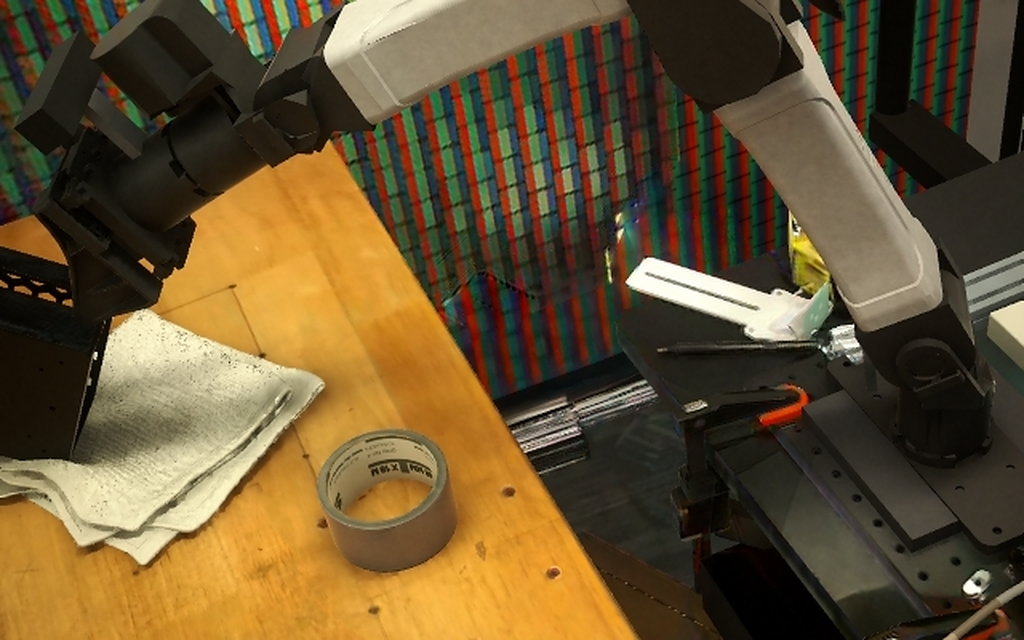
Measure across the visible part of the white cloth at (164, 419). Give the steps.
Real span ≈ 19.5 cm
Edges: (68, 529), (228, 347)
Span in pixels = √((228 - 68)² + (529 - 347)²) = 242 px
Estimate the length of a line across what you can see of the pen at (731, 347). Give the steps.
Real span ≈ 13.0 cm
Edges: (657, 349), (823, 345)
Span in pixels = √((823 - 657)² + (349 - 345)²) = 166 px
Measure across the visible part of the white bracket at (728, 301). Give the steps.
Real span ≈ 17.2 cm
Edges: (627, 287), (828, 316)
Span in pixels = √((828 - 627)² + (316 - 287)²) = 203 px
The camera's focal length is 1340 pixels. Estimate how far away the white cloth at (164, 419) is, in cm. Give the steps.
Distance from the camera = focal length × real span / span in pixels = 1340 × 19.5 / 242 = 108.0 cm
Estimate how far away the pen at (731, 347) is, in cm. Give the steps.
Distance from the camera = focal length × real span / span in pixels = 1340 × 13.0 / 166 = 104.9 cm
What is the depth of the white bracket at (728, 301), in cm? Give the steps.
Distance from the camera = focal length × real span / span in pixels = 1340 × 17.2 / 203 = 113.5 cm
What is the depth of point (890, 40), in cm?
127.6
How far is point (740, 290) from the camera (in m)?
1.122
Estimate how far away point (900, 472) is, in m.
0.925
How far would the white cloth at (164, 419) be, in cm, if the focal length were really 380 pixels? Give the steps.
Distance from the camera = focal length × real span / span in pixels = 380 × 19.5 / 242 = 30.6 cm
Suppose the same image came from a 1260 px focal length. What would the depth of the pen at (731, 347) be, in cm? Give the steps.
Distance from the camera = focal length × real span / span in pixels = 1260 × 13.0 / 166 = 98.7 cm
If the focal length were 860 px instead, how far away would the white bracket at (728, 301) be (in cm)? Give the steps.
Distance from the camera = focal length × real span / span in pixels = 860 × 17.2 / 203 = 72.9 cm
